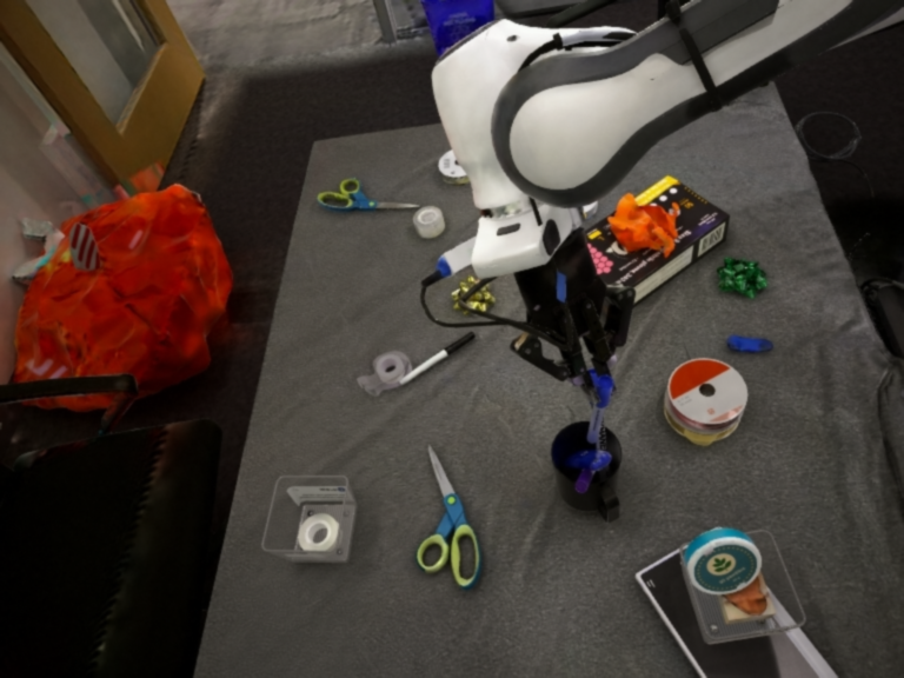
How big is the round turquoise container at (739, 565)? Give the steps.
Real span ≈ 7.5 cm
Edges: (688, 572), (758, 549)
Span in the image = √((758 - 688)² + (572 - 549)²) = 74 px
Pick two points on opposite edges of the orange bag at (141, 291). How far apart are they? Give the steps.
Real span ≈ 61.7 cm
Edges: (25, 294), (230, 289)
Span in the image = √((230 - 25)² + (294 - 289)²) = 205 px
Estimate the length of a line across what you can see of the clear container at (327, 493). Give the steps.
Real span ≈ 11.3 cm
Edges: (267, 519), (355, 519)
Span in the image = 355 - 267 = 88 px
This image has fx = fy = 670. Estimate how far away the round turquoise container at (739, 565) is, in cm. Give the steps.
Depth = focal length · real span / span in the image = 670 · 7.5 / 74 = 67.9 cm
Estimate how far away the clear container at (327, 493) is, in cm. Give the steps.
Depth = focal length · real span / span in the image = 670 · 11.3 / 88 = 86.0 cm
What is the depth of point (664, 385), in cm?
94.2
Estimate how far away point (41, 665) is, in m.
1.143
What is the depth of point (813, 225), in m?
1.055
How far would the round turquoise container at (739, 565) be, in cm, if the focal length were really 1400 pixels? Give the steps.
Depth = focal length · real span / span in the image = 1400 · 7.5 / 74 = 141.9 cm
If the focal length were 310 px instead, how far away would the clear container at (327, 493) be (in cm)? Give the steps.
Depth = focal length · real span / span in the image = 310 · 11.3 / 88 = 39.8 cm
